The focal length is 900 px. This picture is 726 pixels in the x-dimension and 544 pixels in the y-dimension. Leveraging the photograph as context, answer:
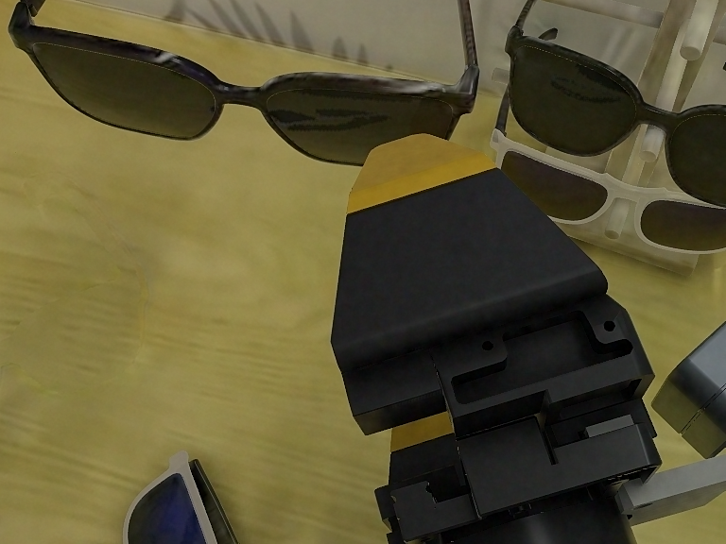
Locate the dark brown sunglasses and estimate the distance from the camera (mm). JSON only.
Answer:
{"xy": [377, 107], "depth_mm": 276}

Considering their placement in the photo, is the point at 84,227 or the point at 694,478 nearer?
the point at 694,478

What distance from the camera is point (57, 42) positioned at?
0.276 meters

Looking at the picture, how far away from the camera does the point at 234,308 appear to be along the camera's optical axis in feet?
1.635

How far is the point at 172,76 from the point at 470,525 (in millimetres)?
161

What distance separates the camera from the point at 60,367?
483 millimetres

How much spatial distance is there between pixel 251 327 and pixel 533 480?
1.026 feet

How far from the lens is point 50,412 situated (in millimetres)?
470

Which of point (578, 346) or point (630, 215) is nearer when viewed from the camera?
point (578, 346)

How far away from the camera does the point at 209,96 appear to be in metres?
0.285

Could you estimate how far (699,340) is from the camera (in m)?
0.482

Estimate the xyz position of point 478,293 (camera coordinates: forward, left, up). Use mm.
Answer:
(191, -25, -5)

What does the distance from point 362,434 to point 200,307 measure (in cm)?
11.7

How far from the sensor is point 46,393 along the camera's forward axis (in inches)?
18.72

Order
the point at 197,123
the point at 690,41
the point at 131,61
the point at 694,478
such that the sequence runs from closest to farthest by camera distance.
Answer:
1. the point at 694,478
2. the point at 131,61
3. the point at 197,123
4. the point at 690,41

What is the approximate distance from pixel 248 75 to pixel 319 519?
0.964 feet

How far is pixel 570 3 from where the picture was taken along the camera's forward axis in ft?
1.433

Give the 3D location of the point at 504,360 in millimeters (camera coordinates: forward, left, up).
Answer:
(190, -30, -19)
